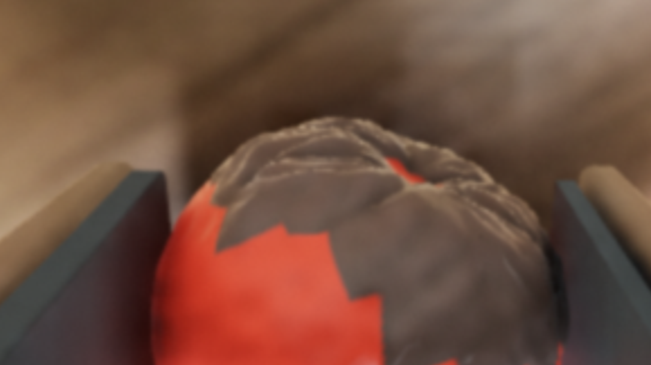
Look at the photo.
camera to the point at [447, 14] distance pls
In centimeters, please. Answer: Somewhere near 8.6 cm.
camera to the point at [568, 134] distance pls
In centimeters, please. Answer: Somewhere near 8.9 cm.
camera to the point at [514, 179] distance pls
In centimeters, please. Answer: Somewhere near 9.2 cm.
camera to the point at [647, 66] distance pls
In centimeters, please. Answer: Somewhere near 8.6 cm.
